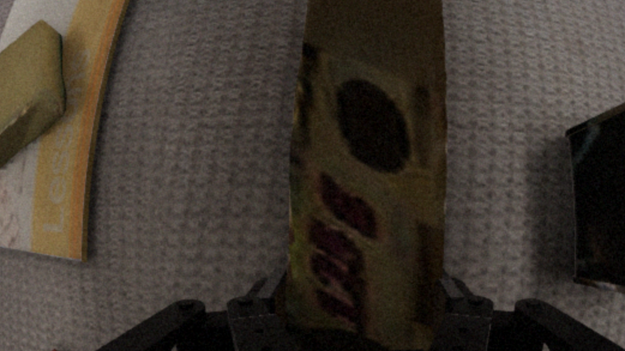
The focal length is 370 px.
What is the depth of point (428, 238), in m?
0.134
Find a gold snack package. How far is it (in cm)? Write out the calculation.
Location: (390, 133)
Edge pixels: (290, 152), (446, 156)
Apparent size = sqrt((446 - 290)^2 + (156 - 152)^2) = 156 px
True size: about 5.8 cm
Depth = focal length * true size / apparent size = 370 * 5.8 / 156 = 13.8 cm
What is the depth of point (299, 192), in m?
0.133
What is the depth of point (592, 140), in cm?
15.4
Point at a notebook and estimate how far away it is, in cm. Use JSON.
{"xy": [54, 211], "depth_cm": 17.1}
